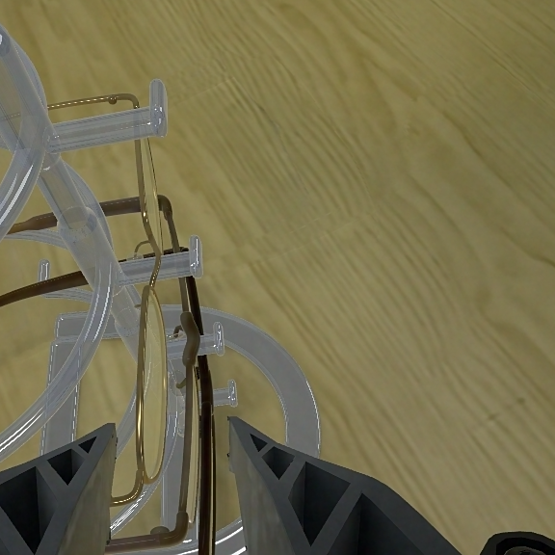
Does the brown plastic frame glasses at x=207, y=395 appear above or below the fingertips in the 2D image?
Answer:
The brown plastic frame glasses at x=207, y=395 appears above the fingertips in the 2D image.
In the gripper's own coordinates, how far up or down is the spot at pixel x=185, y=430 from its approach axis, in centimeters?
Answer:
The TCP, moving up or down in the gripper's frame to center on the spot at pixel x=185, y=430, needs to go 3.3 centimeters down.
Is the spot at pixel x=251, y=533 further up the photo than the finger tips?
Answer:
No.
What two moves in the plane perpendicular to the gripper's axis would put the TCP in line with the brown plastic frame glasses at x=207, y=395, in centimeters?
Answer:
The alignment correction needed for the brown plastic frame glasses at x=207, y=395 in the tool frame is 1.5 centimeters right and 4.7 centimeters down.
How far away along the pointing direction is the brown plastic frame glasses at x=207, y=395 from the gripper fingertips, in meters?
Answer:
The brown plastic frame glasses at x=207, y=395: 0.142 meters.
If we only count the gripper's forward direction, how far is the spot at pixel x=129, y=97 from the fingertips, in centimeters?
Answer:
Estimated 10.7 centimeters.
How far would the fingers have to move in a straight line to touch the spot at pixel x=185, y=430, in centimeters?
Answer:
Distance is 8.5 centimeters.
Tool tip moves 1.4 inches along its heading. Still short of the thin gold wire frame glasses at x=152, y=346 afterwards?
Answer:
yes
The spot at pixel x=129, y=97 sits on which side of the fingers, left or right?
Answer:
Going by the photo, left.
